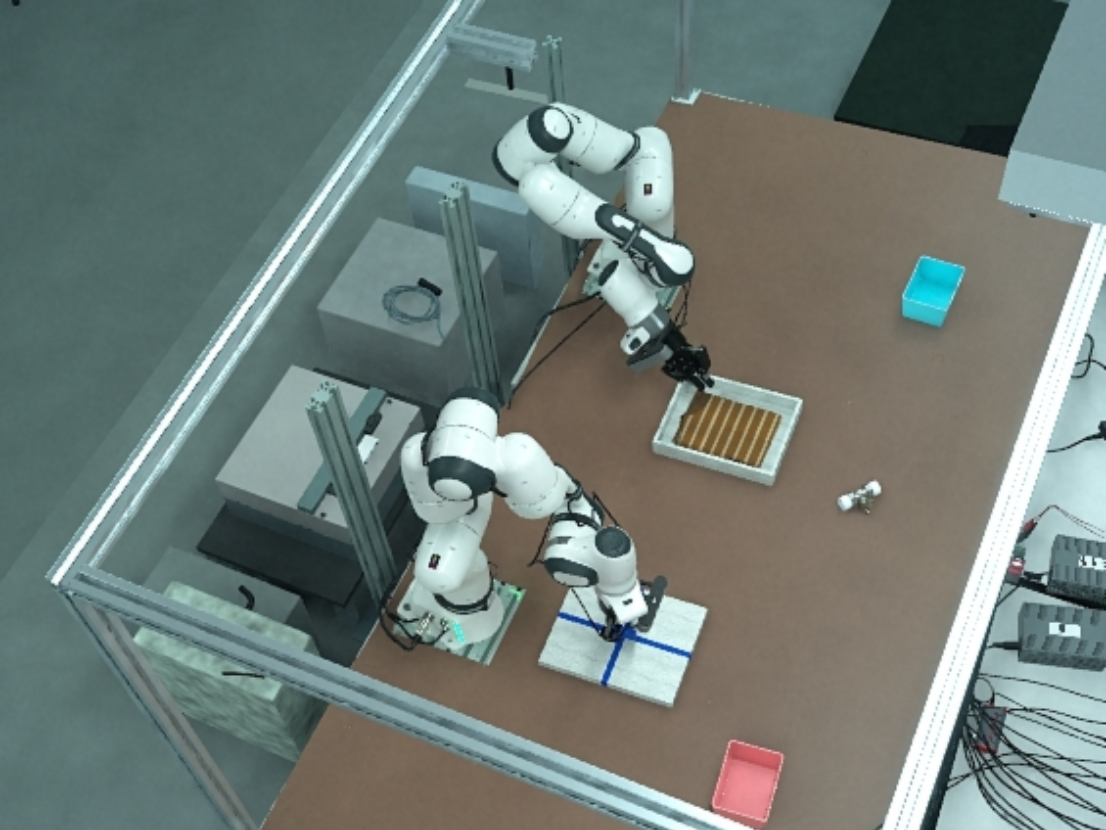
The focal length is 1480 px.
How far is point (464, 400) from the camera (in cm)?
265.6
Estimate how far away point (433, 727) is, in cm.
185.1
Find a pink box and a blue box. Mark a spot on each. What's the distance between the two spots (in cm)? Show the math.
Pink box: at (758, 776), depth ≈ 296.9 cm
Blue box: at (922, 302), depth ≈ 359.0 cm
Offset in the image plane ≈ 114.3 cm
Depth offset = 359.0 - 296.9 = 62.1 cm
Distance = √(offset in the image plane² + depth offset²) = √(114.3² + 62.1²) = 130.1 cm
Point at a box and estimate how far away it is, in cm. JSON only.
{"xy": [789, 406], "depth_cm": 344.8}
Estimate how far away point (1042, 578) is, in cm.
315.5
